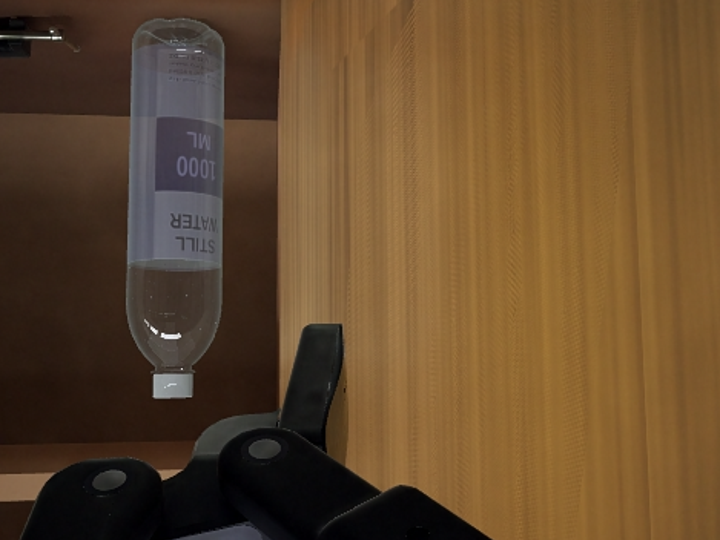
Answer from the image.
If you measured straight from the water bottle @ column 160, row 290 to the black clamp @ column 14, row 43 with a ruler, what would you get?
Just about 22.1 cm.
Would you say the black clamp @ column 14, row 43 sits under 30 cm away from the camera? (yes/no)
No
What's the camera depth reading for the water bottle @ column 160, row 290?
The camera is 67.3 cm from the water bottle @ column 160, row 290.
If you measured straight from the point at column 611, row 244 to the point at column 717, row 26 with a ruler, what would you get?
Roughly 7.0 cm in a straight line.
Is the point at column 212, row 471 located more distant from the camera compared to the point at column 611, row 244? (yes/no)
No
